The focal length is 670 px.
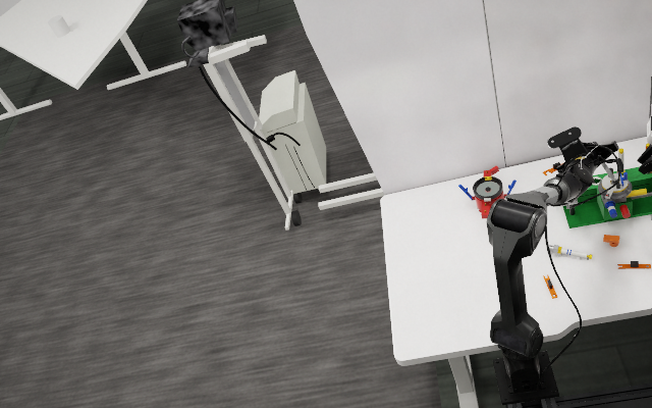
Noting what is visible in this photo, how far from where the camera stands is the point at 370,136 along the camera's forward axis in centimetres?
191.7

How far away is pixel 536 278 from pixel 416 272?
1.036 feet

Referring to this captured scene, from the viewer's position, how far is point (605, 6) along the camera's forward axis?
5.347 feet

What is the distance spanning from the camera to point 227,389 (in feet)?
8.748

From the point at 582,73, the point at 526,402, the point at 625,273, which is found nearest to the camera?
the point at 526,402

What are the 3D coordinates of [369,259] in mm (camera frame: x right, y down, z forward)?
(190, 244, 2919)

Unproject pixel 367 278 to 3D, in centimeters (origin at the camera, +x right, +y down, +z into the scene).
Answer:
(17.6, 32.0, 284.6)

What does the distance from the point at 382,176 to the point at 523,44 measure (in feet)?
1.848

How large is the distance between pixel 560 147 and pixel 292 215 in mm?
1785

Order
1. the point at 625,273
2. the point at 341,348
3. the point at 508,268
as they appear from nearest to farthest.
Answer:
the point at 508,268, the point at 625,273, the point at 341,348

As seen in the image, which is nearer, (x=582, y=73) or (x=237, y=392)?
(x=582, y=73)

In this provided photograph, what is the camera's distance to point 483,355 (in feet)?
7.964

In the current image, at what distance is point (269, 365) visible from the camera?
105.69 inches

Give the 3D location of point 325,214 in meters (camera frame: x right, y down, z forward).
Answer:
(-0.002, 0.052, 3.205)

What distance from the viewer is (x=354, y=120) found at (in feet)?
6.167

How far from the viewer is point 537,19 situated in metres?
1.664

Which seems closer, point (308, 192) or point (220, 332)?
point (220, 332)

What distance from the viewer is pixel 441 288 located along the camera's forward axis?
175.8 centimetres

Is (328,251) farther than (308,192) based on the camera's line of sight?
No

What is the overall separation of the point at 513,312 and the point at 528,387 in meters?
0.212

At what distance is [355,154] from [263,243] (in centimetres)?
68.5

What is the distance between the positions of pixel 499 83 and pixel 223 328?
1671 millimetres

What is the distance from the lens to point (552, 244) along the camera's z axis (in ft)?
5.736
